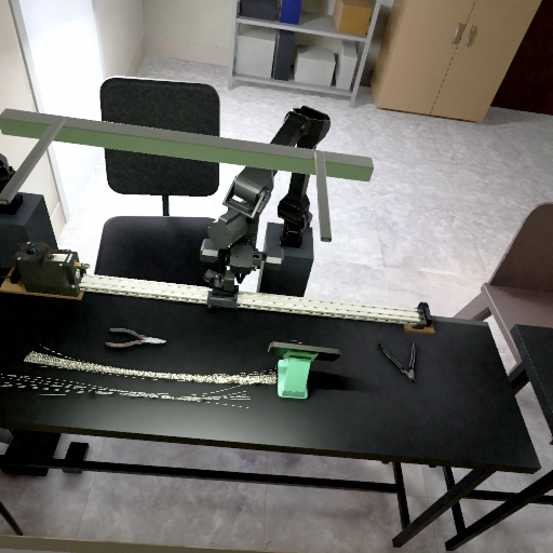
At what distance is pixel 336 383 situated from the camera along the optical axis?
104.6 centimetres

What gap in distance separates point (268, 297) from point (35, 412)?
1.846 feet

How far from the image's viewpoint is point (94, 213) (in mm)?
2499

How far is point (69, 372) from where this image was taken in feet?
3.205

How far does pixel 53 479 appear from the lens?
5.139ft

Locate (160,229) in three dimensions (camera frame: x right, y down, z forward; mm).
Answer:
(-455, -184, 1810)

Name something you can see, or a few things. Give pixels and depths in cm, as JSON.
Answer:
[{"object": "black phone", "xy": [333, 355], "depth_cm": 94.8}, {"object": "pliers", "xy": [145, 338], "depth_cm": 104.8}, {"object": "wire cutters", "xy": [414, 360], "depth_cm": 111.1}, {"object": "mint green phone stand", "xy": [288, 367], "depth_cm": 96.3}, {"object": "aluminium rail", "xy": [400, 315], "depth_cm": 117.7}]

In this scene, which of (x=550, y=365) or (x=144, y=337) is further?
(x=550, y=365)

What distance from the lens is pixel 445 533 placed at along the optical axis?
1.619 meters

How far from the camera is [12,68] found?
68.20 inches

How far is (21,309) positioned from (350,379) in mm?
776

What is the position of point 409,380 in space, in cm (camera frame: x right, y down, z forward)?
(31.1, 24.3, 107.9)

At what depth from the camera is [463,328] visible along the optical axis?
3.982 feet

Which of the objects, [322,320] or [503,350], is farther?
[503,350]

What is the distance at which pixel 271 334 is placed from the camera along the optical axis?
1.117 m

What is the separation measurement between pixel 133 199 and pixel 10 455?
1526 millimetres

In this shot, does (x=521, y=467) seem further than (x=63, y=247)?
No

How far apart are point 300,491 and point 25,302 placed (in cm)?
112.9
